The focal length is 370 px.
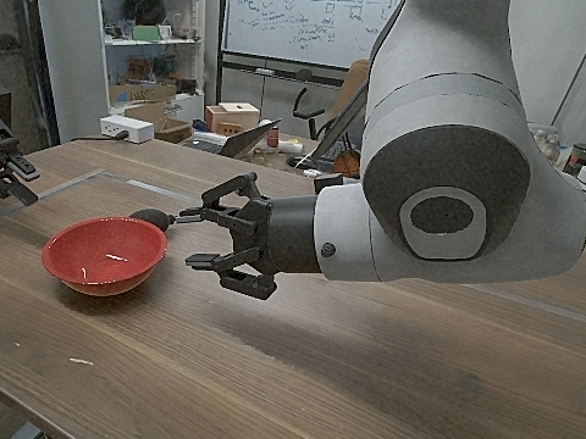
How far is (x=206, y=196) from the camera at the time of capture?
38.1cm

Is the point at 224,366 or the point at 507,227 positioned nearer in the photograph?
the point at 507,227

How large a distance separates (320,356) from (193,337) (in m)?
0.16

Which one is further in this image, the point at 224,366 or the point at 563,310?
the point at 563,310

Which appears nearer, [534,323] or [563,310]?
[534,323]

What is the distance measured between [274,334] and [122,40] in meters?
2.07

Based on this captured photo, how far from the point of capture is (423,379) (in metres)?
0.46

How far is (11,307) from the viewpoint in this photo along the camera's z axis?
436 mm

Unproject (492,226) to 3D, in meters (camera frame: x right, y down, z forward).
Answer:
(0.108, 0.003, 0.225)

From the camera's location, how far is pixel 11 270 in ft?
1.62

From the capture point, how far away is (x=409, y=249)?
258 millimetres

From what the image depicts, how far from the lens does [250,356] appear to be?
1.447 feet

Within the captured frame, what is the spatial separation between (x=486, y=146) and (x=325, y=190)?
153 millimetres

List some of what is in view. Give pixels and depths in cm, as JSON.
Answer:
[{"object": "white box", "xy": [121, 123], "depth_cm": 99.3}, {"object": "red bowl", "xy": [70, 253], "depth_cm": 50.5}]

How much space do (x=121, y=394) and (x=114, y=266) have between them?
0.22 m

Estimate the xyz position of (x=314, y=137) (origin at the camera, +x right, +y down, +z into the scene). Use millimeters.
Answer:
(106, -474, 2166)

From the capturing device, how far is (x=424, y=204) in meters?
0.23

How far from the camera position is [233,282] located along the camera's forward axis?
401mm
